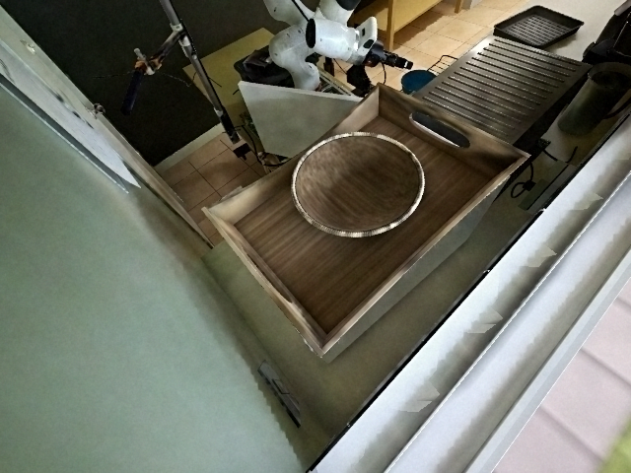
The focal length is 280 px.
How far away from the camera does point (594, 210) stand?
46.8cm

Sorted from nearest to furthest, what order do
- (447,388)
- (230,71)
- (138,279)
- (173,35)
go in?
(138,279) → (447,388) → (173,35) → (230,71)

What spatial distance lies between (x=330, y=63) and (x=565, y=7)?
1.13 metres

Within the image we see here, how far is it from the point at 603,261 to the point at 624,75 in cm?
81.7

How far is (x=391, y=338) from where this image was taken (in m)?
0.72

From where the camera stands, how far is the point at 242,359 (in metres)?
0.49

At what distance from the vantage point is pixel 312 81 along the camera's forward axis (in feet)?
3.74

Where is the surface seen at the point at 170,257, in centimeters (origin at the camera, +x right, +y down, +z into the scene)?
(-30.0, 4.4, 57.2)

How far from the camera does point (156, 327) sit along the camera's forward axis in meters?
0.29

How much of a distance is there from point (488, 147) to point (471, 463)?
19.89 inches

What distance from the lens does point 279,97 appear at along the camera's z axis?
833mm

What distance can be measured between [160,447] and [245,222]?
17.58 inches

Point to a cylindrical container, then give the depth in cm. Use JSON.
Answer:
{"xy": [595, 98], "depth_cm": 83.9}

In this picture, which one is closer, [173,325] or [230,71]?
[173,325]

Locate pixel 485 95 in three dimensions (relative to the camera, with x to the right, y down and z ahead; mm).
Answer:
(458, -381, 747)

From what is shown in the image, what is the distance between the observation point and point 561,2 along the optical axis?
1.34 metres

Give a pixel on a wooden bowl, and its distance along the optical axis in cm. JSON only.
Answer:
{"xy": [342, 174], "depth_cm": 59.6}

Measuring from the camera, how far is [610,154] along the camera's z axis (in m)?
0.52

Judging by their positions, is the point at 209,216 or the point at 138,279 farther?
the point at 209,216
